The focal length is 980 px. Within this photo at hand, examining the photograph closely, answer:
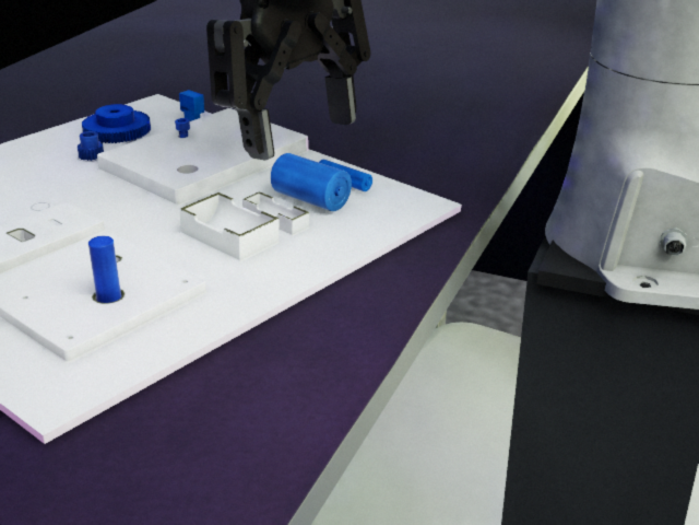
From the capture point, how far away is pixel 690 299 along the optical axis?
2.136 feet

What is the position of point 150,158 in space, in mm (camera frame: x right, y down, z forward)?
(-168, -88, 826)

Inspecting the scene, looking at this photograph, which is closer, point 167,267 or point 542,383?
point 167,267

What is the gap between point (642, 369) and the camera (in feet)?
2.32

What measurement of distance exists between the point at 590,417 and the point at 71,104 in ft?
1.96

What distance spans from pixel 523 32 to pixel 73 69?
1.785ft

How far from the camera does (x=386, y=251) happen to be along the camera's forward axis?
2.369ft

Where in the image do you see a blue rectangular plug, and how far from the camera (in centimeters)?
(192,106), 92.4 centimeters

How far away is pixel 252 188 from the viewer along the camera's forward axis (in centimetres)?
80.6

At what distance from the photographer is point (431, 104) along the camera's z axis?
99.8cm

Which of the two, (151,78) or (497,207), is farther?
(151,78)

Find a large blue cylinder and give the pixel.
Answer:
(305, 187)

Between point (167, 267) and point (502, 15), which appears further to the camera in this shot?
point (502, 15)

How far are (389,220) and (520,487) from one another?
245 mm

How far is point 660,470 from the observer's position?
2.434 ft

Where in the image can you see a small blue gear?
(86, 140)

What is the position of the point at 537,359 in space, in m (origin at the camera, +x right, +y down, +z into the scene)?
(0.141, 0.072, 0.737)

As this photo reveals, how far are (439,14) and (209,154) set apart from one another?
1.863ft

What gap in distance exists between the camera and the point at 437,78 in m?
1.07

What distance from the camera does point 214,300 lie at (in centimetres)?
65.4
